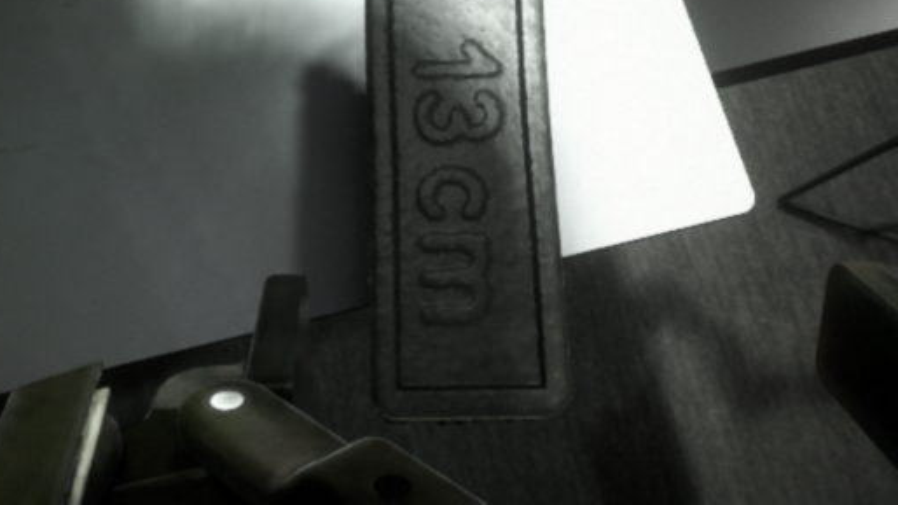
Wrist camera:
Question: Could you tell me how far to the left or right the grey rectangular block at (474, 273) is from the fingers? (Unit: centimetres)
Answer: 0.5cm left

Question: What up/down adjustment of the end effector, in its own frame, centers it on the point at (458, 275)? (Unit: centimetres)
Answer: 2.9cm down

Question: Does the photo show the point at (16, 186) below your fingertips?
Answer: no

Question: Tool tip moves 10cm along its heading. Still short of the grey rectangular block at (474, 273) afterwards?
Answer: no

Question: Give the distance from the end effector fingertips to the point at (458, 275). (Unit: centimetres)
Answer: 7.4cm

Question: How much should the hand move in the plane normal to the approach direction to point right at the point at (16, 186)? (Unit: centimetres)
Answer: 14.0cm left; 2.1cm down

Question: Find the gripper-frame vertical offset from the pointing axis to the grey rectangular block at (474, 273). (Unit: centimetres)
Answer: 2.8cm down

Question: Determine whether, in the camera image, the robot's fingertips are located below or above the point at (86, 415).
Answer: above

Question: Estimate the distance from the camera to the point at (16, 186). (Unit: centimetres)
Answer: 28.5cm

